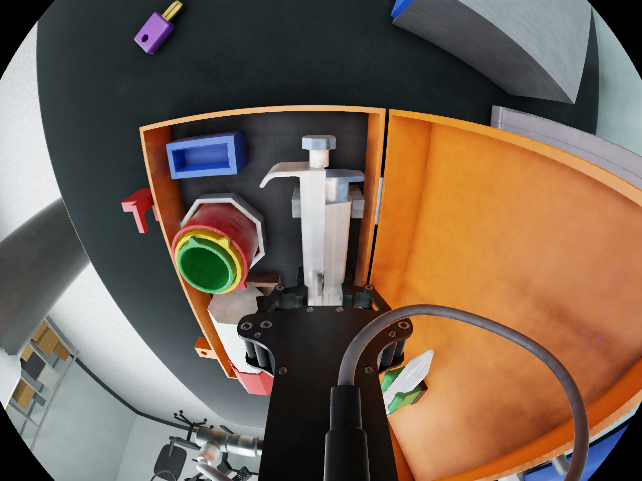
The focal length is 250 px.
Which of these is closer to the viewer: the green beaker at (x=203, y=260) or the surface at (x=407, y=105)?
surface at (x=407, y=105)
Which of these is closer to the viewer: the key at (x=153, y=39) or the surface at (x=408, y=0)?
surface at (x=408, y=0)
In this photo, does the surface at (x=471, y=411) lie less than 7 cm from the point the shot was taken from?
no
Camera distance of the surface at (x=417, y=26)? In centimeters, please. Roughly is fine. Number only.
10
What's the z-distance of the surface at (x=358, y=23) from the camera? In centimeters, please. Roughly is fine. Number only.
11
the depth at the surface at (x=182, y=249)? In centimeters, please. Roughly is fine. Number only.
14
